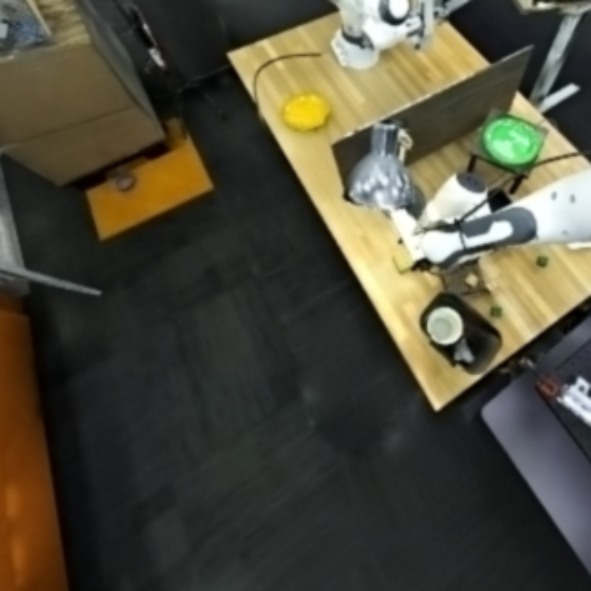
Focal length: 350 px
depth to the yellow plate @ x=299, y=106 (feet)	4.1
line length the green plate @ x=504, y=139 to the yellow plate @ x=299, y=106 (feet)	2.5
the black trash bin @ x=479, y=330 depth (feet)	2.8
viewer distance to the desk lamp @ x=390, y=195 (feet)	2.0
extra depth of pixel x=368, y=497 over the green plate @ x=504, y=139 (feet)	2.5
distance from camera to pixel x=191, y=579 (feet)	5.8
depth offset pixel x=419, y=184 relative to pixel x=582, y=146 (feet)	-1.6
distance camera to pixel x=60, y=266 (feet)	7.4
